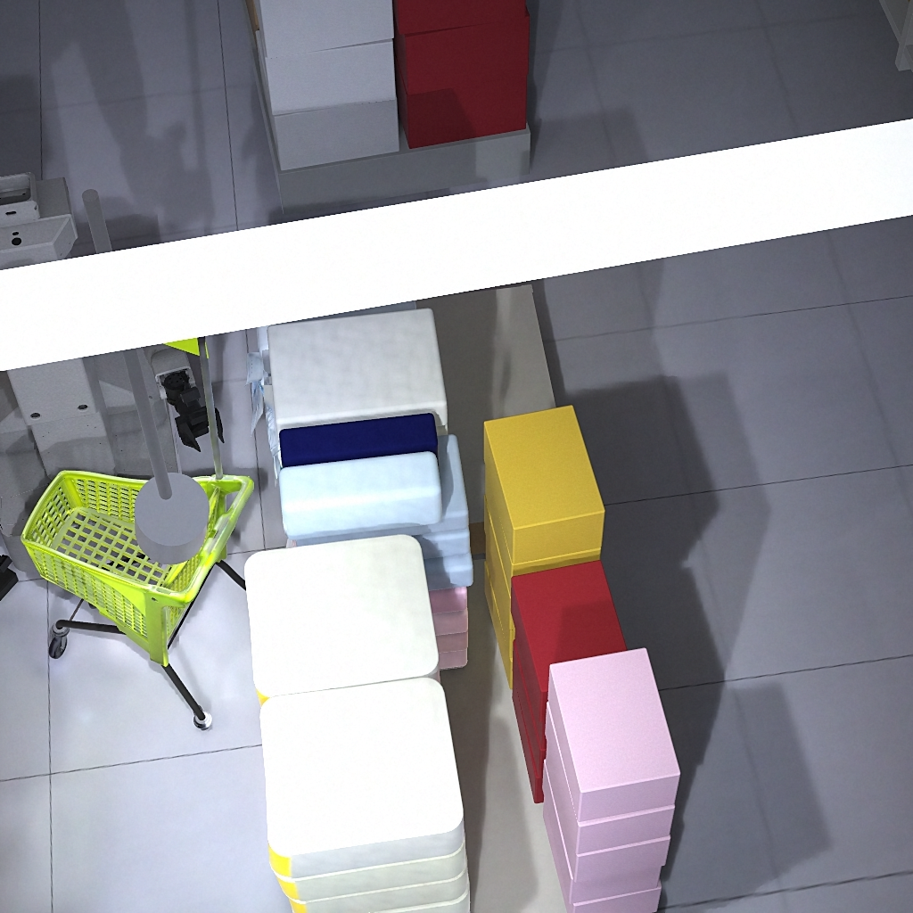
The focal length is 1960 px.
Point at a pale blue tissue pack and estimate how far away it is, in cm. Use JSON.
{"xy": [334, 485], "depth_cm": 438.3}
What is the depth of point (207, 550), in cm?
464.9
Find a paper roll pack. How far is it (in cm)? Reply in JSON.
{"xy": [349, 792], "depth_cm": 406.2}
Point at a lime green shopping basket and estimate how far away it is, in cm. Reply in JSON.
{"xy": [101, 588], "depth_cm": 484.8}
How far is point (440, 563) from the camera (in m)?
4.639
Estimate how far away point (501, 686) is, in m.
5.080
